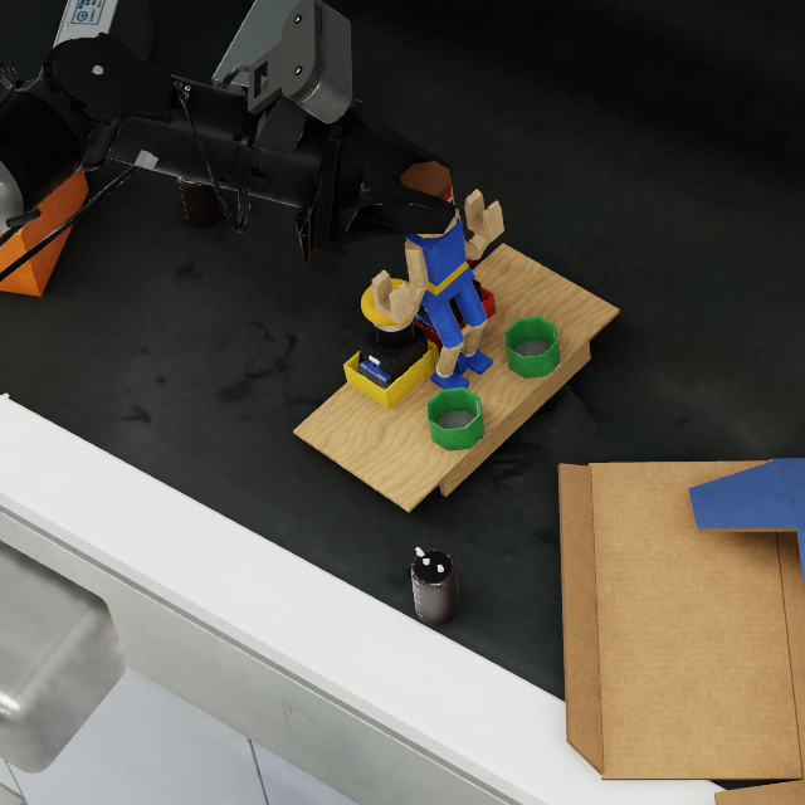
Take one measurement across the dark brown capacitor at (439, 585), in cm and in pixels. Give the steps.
Actual span ≈ 2.8 cm
Opposite edges: (412, 588), (457, 584)
Span in pixels = sqrt((457 - 412)^2 + (588 - 584)^2) = 45 px
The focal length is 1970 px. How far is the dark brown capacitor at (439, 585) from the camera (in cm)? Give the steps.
Distance = focal length * actual span / span in pixels = 1970 * 2.8 / 45 = 122.6 cm
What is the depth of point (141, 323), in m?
1.434
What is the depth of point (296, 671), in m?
1.270
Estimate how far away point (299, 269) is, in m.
1.455
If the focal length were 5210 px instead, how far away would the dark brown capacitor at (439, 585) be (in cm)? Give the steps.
Distance = focal length * actual span / span in pixels = 5210 * 2.8 / 45 = 324.2 cm
